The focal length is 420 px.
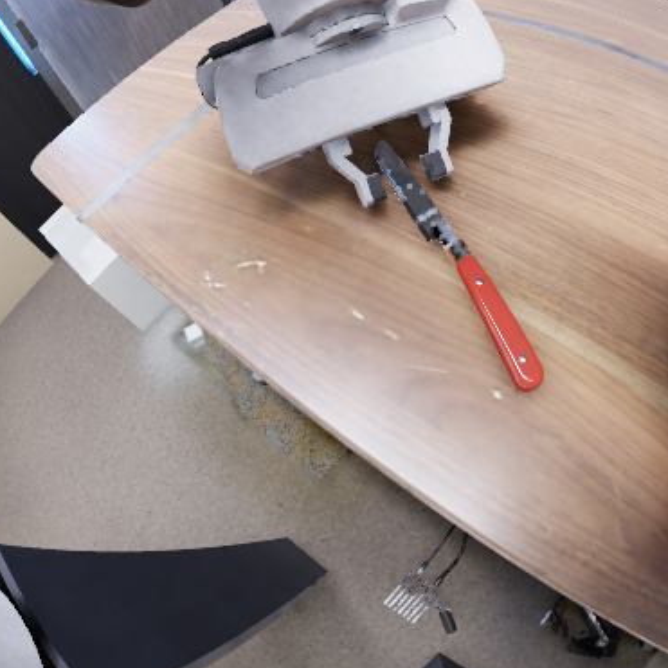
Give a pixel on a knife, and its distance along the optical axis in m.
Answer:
(501, 319), 0.216 m

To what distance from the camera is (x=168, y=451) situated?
113.0 cm

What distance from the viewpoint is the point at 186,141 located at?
0.35 meters

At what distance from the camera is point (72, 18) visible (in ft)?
3.46

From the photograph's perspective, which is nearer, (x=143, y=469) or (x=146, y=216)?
(x=146, y=216)

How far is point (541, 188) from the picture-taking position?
25.9 cm

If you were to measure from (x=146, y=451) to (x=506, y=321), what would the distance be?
117.9 cm

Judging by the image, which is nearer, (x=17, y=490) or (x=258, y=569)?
(x=258, y=569)

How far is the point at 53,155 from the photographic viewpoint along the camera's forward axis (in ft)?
1.32

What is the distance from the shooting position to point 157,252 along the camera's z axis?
0.29 metres

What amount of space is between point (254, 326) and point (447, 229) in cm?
13.5

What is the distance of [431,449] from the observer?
0.21 metres

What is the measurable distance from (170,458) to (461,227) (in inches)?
43.65

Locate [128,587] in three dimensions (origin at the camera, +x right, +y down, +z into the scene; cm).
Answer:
(-17.0, 24.9, 31.0)

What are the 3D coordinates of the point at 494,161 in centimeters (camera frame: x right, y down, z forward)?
(12.4, -11.9, 27.6)

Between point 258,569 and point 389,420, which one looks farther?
point 258,569

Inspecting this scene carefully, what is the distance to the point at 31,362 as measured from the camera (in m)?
1.34

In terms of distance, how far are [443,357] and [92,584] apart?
12.84 inches
